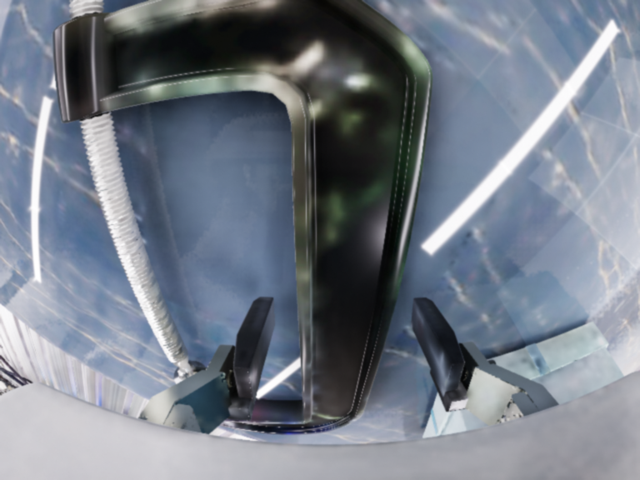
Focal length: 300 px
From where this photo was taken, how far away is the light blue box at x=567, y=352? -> 16 cm
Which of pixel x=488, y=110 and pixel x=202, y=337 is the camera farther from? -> pixel x=202, y=337
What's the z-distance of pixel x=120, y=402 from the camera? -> 26 cm
